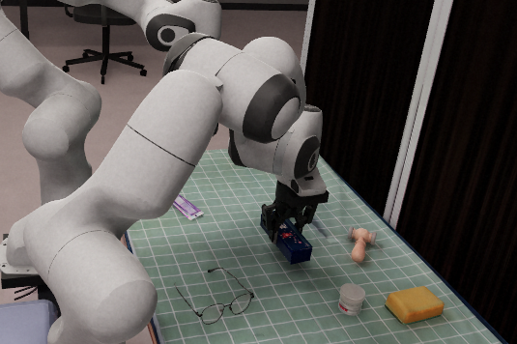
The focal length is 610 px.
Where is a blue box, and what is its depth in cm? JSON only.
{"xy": [293, 253], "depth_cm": 136.3}
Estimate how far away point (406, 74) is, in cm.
199.4
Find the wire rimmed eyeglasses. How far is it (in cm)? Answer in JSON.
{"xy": [208, 316], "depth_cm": 123.4}
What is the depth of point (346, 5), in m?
2.016
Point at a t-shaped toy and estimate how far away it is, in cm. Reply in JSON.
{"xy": [355, 234], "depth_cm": 155.9}
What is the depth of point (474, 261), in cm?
150.5
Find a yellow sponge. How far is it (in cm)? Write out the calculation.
Pixel: (405, 307)
Endpoints: (389, 311), (439, 298)
Size in pixels = sqrt((439 - 389)^2 + (311 - 298)^2) = 52 px
Real size: about 11.4 cm
Depth = focal length * real size / size in pixels = 610 * 11.4 / 52 = 133.7 cm
